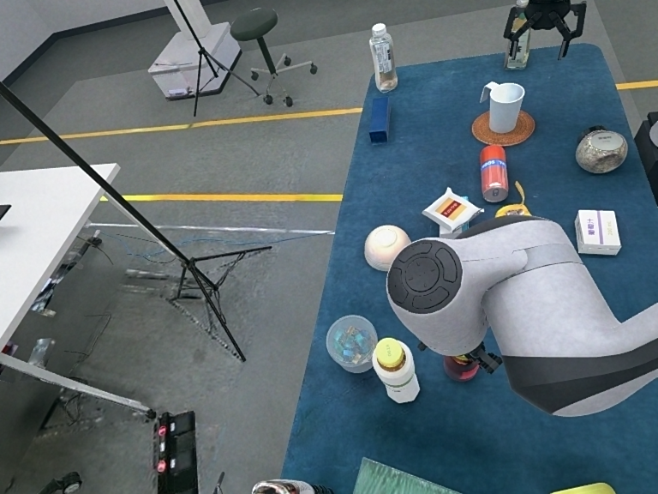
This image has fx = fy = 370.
| the spot at x=216, y=379 camera depth | 161 cm |
| camera range to the white bottle at pixel x=399, y=376 | 55 cm |
| the spot at x=405, y=171 camera distance | 103 cm |
| depth of the orange drink can at pixel x=496, y=161 | 89 cm |
| the clear bottle at pixel x=385, y=57 camera depth | 114 cm |
